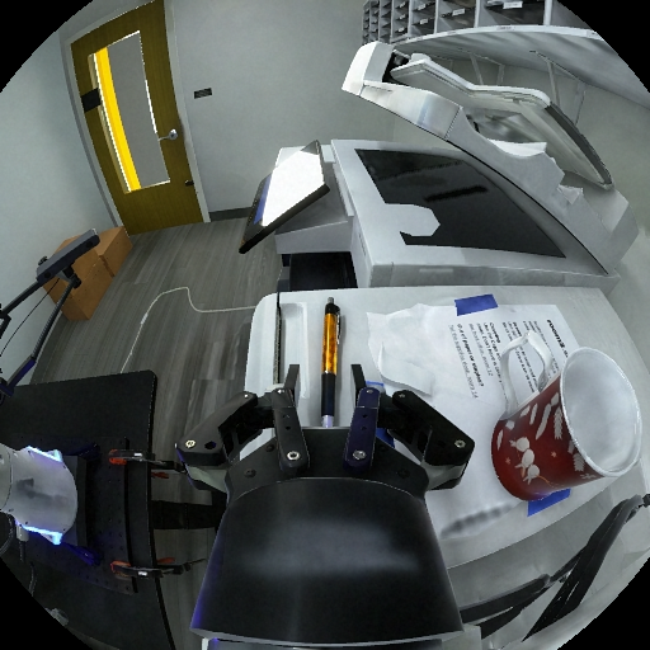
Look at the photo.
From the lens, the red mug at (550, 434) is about 12 cm away.
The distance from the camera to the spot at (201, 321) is 155 cm.
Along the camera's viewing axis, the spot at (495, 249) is 32 cm out.
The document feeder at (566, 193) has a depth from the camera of 23 cm.
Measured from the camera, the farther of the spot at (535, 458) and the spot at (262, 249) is the spot at (262, 249).
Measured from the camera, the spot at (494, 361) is 23 cm away.
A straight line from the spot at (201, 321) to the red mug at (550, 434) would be 169 cm long.
